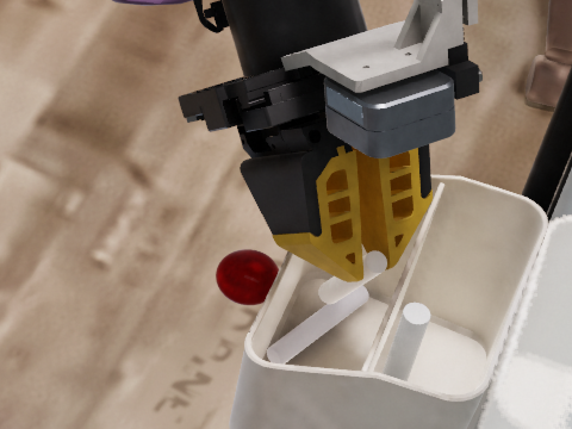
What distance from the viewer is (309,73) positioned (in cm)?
96.6

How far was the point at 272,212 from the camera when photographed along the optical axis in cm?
100.4

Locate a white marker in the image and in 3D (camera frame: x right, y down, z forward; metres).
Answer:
[420, 318], at (0.057, 0.044, 0.977)

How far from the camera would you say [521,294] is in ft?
3.309

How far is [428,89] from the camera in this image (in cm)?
91.5

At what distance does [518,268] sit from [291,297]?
113 millimetres

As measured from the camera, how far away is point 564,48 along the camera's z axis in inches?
96.71

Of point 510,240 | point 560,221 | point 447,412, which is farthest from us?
point 510,240

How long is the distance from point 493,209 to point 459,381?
0.301 ft

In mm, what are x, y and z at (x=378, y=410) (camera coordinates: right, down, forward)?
(39, 84, 990)

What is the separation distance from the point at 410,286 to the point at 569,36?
4.585ft

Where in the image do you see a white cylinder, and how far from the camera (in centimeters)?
[373,261], 100.2 centimeters

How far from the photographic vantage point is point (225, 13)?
1.000m

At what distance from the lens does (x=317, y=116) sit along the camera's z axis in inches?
39.08

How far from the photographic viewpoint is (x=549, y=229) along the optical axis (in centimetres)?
99.8

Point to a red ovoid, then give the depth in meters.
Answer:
(240, 279), 1.046 meters

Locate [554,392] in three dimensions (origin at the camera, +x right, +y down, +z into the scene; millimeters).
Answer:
(60, 40, 518)

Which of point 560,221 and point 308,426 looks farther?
point 308,426

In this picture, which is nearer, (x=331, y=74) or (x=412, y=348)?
(x=331, y=74)
